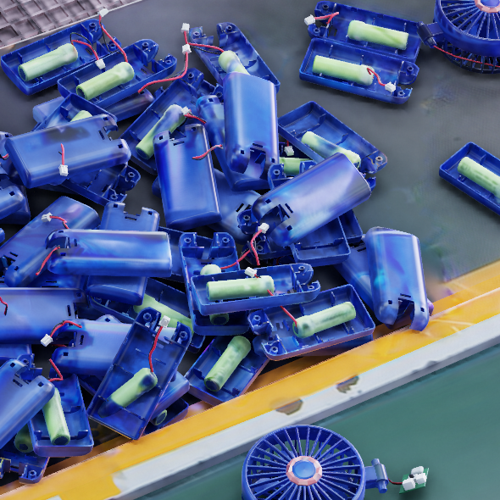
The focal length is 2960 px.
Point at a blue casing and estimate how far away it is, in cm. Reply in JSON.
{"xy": [36, 157], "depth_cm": 220.2}
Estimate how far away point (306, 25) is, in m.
2.413
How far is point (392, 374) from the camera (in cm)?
218.2
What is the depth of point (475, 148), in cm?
233.7
